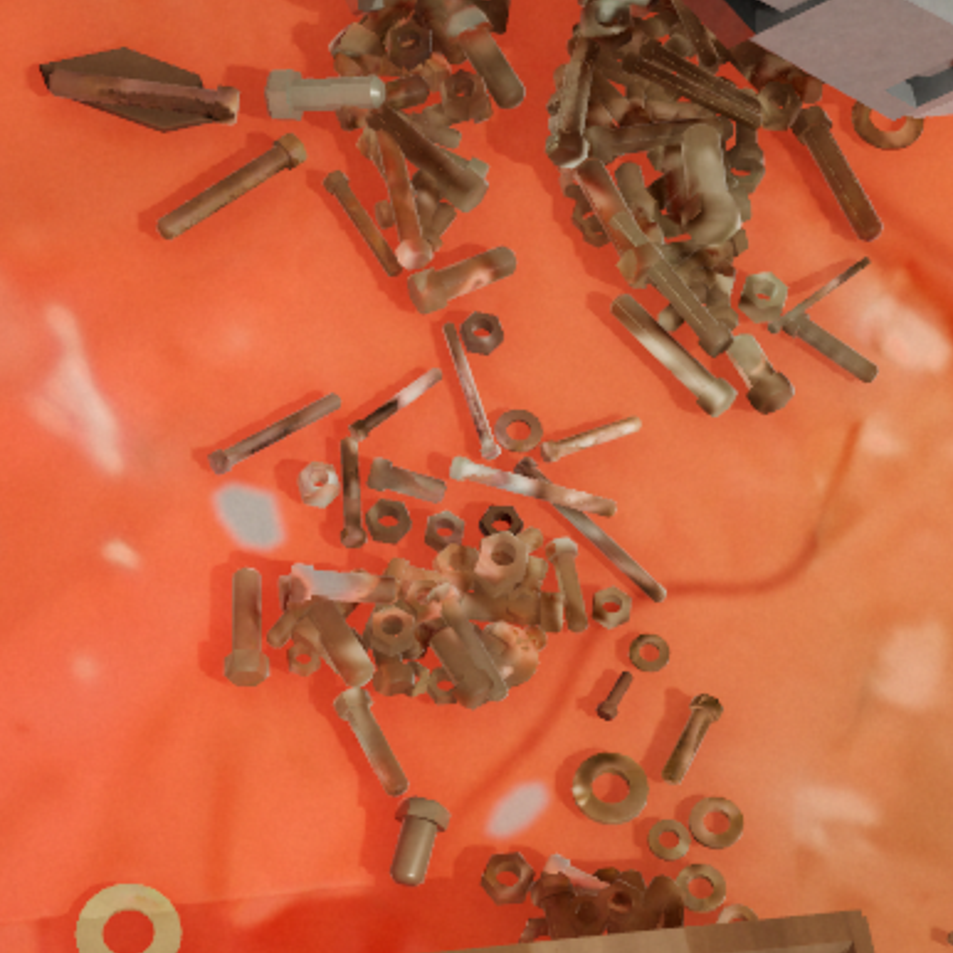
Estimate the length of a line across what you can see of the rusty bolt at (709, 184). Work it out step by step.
Physical size ≈ 3.1 cm
Endpoints: (709, 126), (709, 244)
Apparent size = 244 - 126 = 118 px
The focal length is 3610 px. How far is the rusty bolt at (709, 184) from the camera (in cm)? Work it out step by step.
Distance = focal length × physical size / apparent size = 3610 × 3.1 / 118 = 94.8 cm
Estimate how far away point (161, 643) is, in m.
0.85
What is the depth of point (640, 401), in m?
0.90
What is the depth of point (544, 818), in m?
0.84
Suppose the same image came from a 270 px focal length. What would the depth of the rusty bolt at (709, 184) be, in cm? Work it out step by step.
Distance = focal length × physical size / apparent size = 270 × 3.1 / 118 = 7.1 cm
